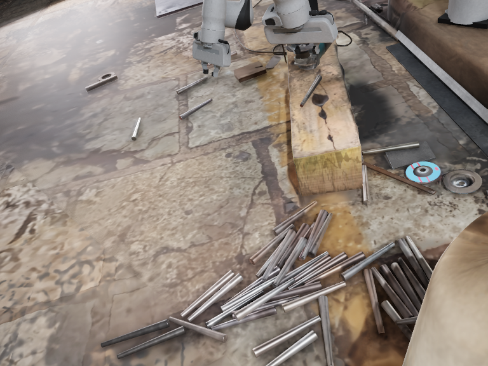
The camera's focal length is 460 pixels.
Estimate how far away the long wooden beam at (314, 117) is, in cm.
125.6
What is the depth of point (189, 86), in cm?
192.1
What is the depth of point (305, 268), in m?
1.041
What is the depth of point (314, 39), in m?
1.232
